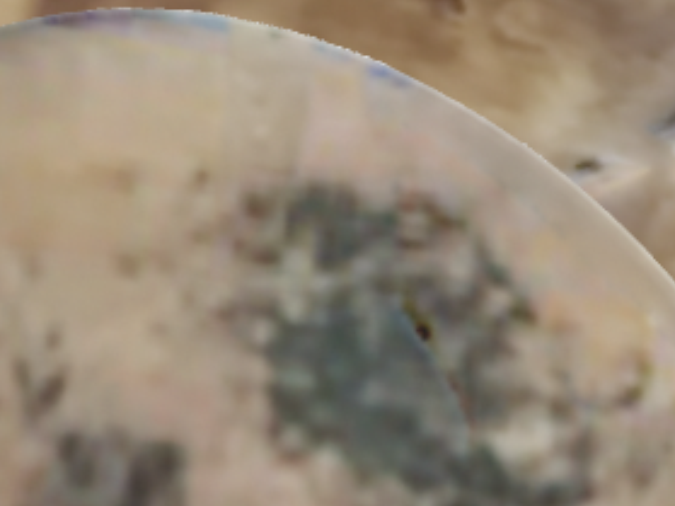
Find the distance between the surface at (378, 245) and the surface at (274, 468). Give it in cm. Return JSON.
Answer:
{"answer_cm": 1.7}
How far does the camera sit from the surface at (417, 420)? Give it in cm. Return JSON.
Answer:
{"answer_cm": 9.8}
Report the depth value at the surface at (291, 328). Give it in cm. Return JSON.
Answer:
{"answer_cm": 9.9}
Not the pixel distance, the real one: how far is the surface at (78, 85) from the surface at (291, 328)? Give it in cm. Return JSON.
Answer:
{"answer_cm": 2.3}
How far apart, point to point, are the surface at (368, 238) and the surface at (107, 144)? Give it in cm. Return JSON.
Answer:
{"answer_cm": 1.9}
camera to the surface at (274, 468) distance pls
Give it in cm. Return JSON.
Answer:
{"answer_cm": 9.7}
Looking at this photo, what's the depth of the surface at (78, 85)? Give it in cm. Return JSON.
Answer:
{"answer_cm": 10.3}
